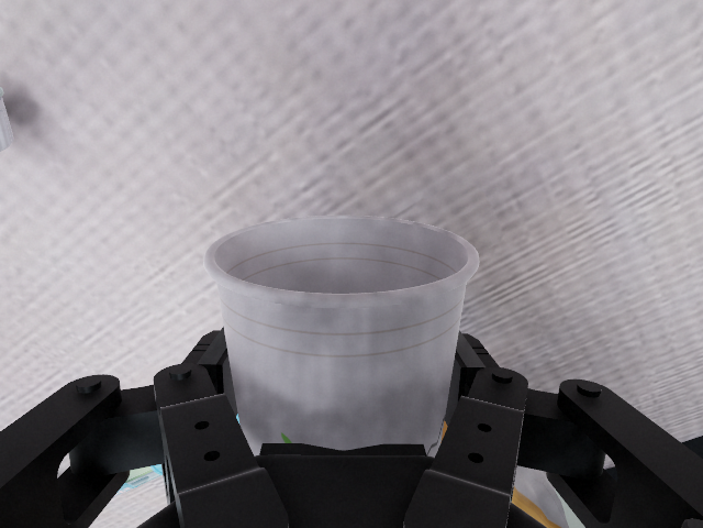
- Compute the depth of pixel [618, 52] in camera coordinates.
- 197 millimeters
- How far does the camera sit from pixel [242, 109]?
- 213 millimeters
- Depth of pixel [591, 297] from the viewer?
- 274 millimeters
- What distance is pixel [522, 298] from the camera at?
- 275 millimeters
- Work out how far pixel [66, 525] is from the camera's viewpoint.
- 86 millimeters
